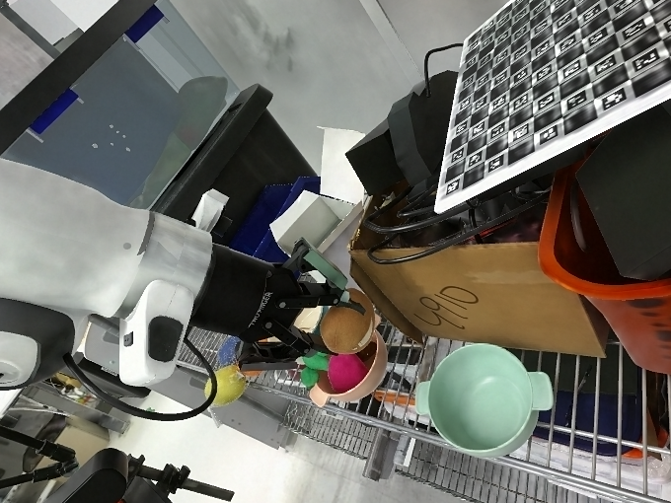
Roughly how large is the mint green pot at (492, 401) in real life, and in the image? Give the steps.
Real span: about 12.1 cm
Opposite edges: (439, 364), (531, 433)
Apparent span = sqrt((531 - 439)^2 + (433 - 364)^2) = 115 px
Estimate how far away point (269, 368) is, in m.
0.399
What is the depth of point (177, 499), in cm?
173.8
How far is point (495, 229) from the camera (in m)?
0.392
